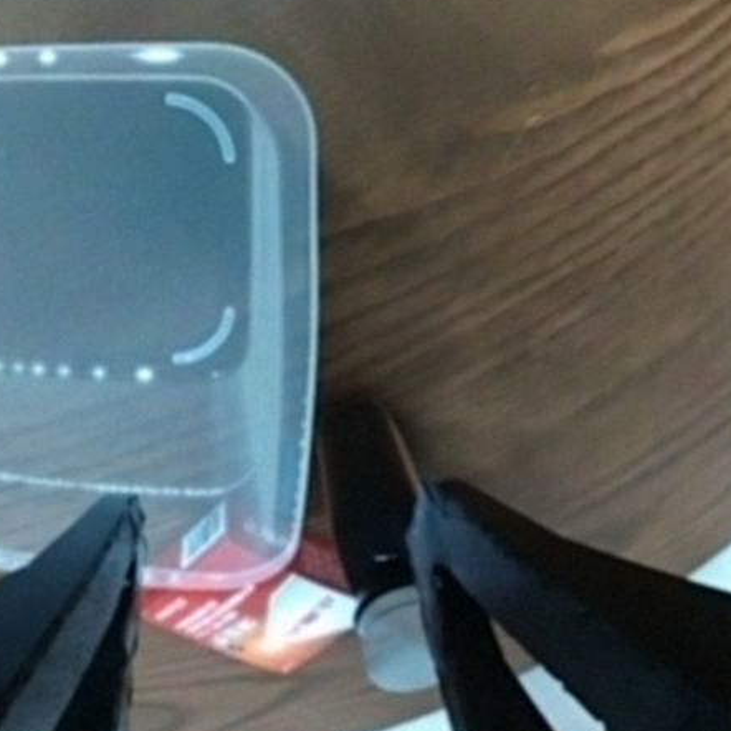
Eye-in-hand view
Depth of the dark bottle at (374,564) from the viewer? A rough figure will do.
I'd say 7 in.
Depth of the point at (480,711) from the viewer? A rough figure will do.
I'd say 3 in.
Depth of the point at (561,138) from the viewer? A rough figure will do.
I'd say 8 in.
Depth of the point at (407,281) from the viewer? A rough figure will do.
I'd say 9 in.
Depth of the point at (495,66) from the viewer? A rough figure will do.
I'd say 8 in.
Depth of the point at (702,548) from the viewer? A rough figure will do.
I'd say 14 in.
